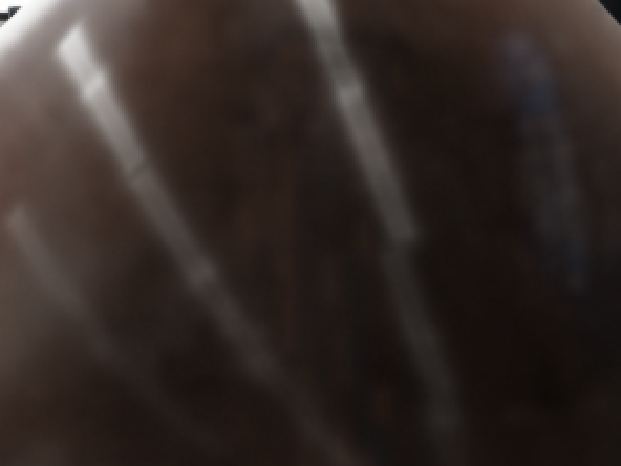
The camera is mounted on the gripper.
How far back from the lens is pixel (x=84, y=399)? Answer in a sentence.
The camera depth at pixel (x=84, y=399) is 0.8 inches.

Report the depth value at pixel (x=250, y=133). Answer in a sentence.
The estimated depth of pixel (x=250, y=133) from the camera is 1.0 inches.

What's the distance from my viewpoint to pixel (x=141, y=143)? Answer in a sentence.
From the lens, pixel (x=141, y=143) is about 1.0 inches away.

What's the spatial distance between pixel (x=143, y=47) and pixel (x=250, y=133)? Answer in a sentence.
The real-world distance between pixel (x=143, y=47) and pixel (x=250, y=133) is approximately 0.3 inches.

